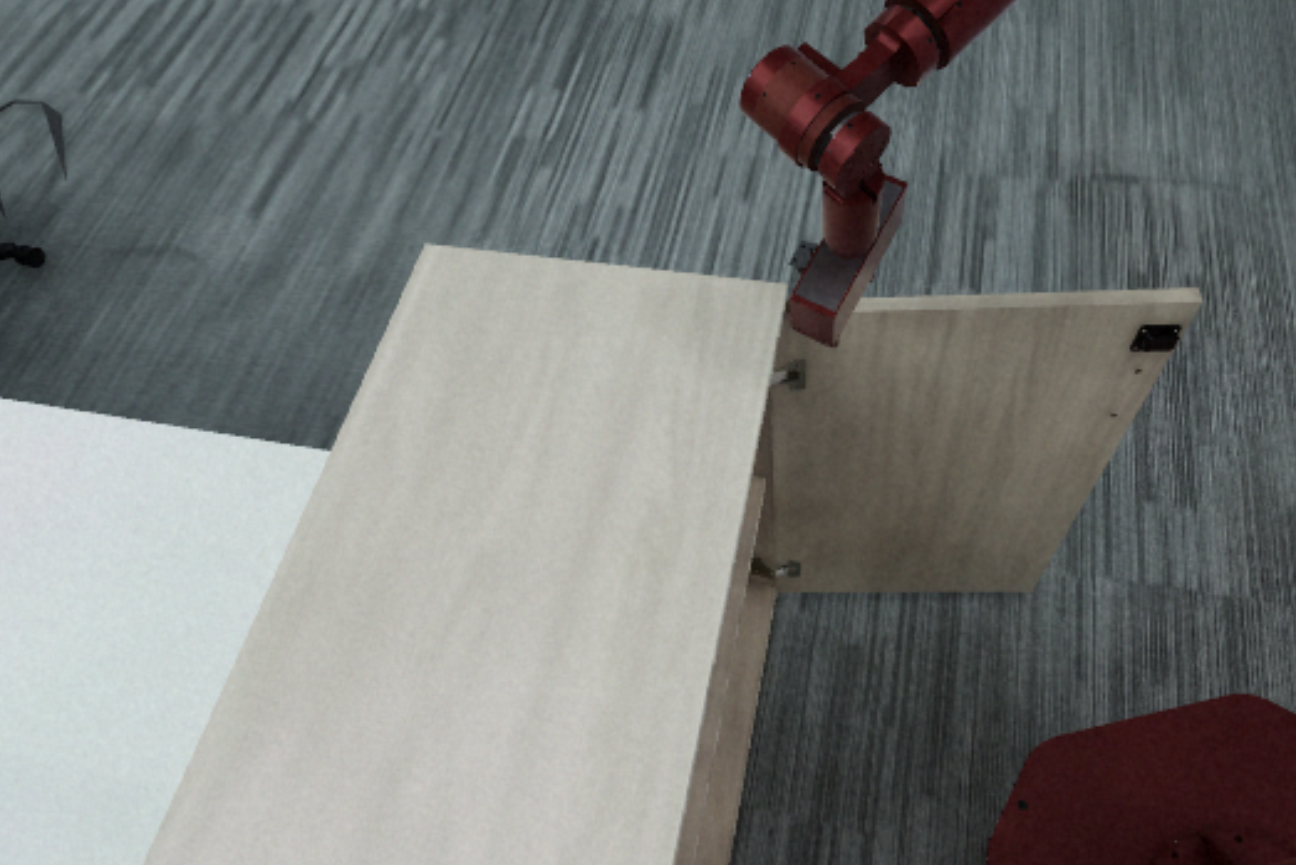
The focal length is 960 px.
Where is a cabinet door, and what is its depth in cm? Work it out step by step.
Location: (928, 439)
Opposite edges: (773, 449), (1119, 439)
Size in pixels = sqrt((1119 - 773)^2 + (449 - 439)^2) = 346 px
Physical size ≈ 43.8 cm
Distance from the camera = focal length * physical size / size in pixels = 960 * 43.8 / 346 = 121.5 cm
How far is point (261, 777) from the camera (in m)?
0.79
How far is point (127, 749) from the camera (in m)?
0.97
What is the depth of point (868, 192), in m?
0.73
